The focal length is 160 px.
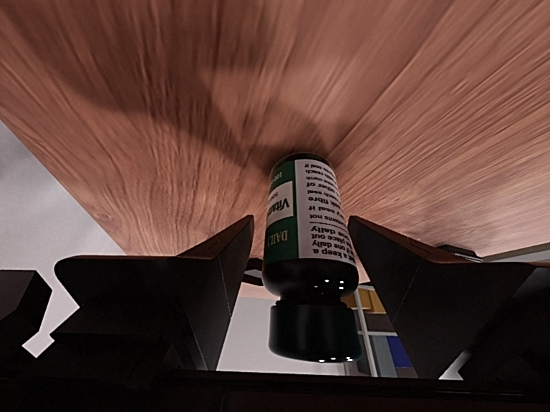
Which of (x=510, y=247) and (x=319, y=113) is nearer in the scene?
(x=319, y=113)

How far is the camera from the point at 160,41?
0.232 feet

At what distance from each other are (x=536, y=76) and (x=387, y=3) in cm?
8.2

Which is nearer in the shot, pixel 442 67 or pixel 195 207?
pixel 442 67

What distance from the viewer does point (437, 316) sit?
5.3 cm

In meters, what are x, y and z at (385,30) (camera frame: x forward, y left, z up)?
(0.065, -0.044, 0.070)

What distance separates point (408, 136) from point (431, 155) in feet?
0.09

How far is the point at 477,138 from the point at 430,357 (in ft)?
0.41

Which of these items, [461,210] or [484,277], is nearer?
[484,277]

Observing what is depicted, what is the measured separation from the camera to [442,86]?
0.262 ft

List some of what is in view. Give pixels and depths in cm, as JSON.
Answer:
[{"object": "pill bottle", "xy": [305, 264], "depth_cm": 6.8}]

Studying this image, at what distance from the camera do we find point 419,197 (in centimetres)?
14.7

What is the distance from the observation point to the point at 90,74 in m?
0.08

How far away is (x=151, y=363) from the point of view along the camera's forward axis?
3.6 centimetres

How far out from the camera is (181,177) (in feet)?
0.46

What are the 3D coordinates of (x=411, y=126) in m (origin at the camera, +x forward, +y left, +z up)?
(0.096, -0.080, 0.047)

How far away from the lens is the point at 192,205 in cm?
17.4

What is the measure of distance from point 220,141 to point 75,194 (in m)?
0.18
